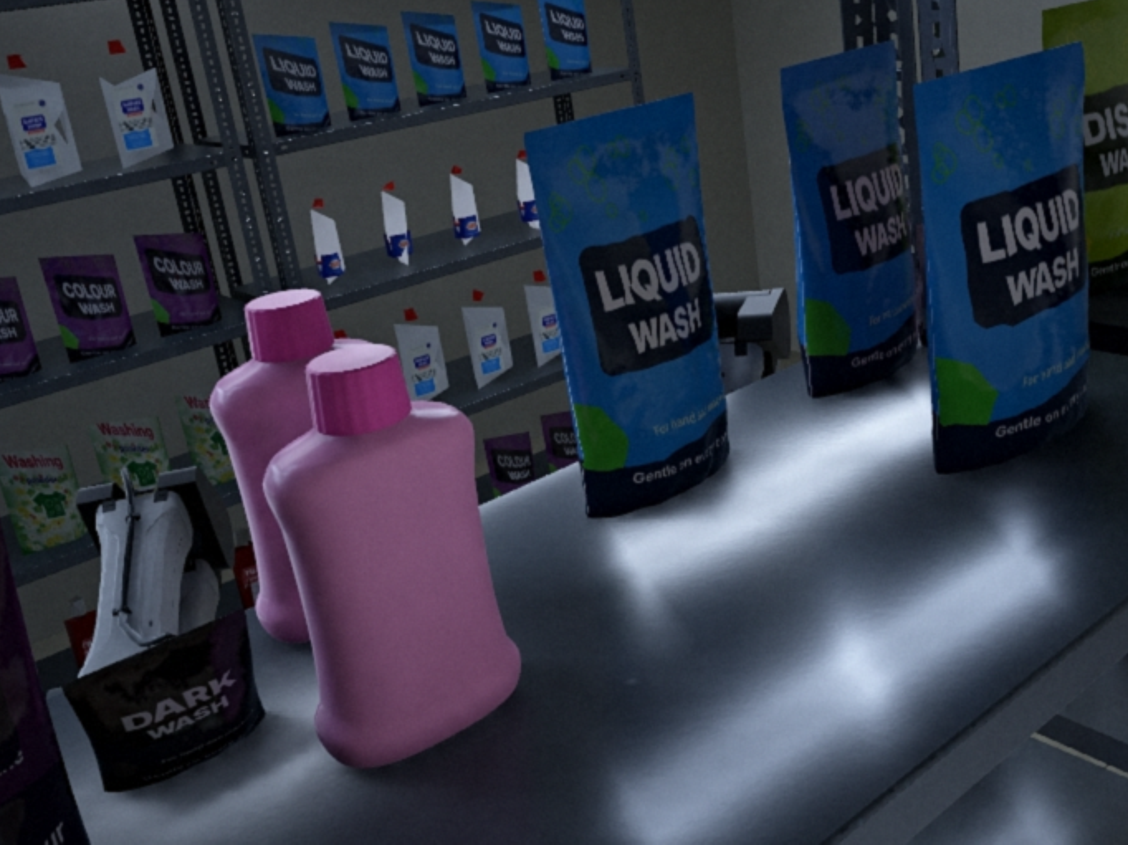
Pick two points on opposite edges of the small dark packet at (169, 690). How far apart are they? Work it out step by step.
True size ≈ 5.7 cm
Edges: (151, 646), (200, 762)
Size in the image = sqrt((200 - 151)^2 + (762 - 646)^2) = 126 px
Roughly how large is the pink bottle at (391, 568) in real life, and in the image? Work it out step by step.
True size ≈ 18.3 cm
Edges: (344, 347), (430, 747)
Size in the image = sqrt((430 - 344)^2 + (747 - 347)^2) = 409 px
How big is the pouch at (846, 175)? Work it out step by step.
True size ≈ 24.1 cm
Edges: (838, 53), (861, 386)
Size in the image = sqrt((861 - 838)^2 + (386 - 53)^2) = 334 px
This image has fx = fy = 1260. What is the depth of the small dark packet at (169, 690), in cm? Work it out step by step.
Depth = focal length * true size / size in the image = 1260 * 5.7 / 126 = 57.0 cm
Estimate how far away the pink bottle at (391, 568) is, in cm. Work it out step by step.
Depth = focal length * true size / size in the image = 1260 * 18.3 / 409 = 56.4 cm
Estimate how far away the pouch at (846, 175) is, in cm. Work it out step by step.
Depth = focal length * true size / size in the image = 1260 * 24.1 / 334 = 90.9 cm
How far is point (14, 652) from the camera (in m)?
0.48
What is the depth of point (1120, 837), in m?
1.00
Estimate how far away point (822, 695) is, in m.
0.58
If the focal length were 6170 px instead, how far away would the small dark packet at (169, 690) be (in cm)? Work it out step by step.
Depth = focal length * true size / size in the image = 6170 * 5.7 / 126 = 279.1 cm
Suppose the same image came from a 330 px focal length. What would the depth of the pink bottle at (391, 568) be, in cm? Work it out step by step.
Depth = focal length * true size / size in the image = 330 * 18.3 / 409 = 14.8 cm
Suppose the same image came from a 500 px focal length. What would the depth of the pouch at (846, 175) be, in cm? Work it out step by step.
Depth = focal length * true size / size in the image = 500 * 24.1 / 334 = 36.1 cm
